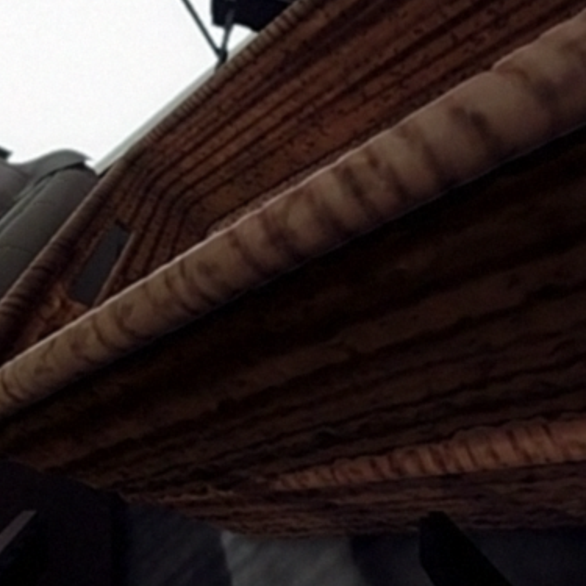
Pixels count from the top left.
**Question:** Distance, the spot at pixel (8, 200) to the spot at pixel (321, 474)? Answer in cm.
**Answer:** 75.8 centimeters.

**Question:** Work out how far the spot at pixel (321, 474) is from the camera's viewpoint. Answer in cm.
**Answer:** 15.7 centimeters.

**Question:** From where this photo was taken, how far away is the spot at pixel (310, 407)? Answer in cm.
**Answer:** 11.4 centimeters.

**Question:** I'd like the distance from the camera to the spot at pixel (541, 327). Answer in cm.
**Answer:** 9.4 centimeters.

